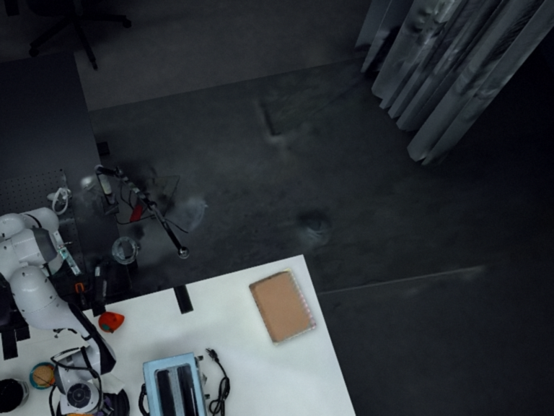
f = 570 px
The z-distance from the camera to the brown rectangular slab @ 278,316 is 2.33 m.
Seen from the camera, the red plush fruit @ 105,321 lies at a depth of 2.18 m.
From the red plush fruit @ 105,321 to the brown rectangular slab @ 278,316 it is 0.67 m.
The Euclidean distance from the light blue toaster oven @ 179,391 to the point at 372,282 measures 1.54 m.
The camera depth at the light blue toaster oven @ 179,391 is 2.02 m.
Of the pair the point at 54,263 and the point at 203,204, the one farther out is the point at 203,204.
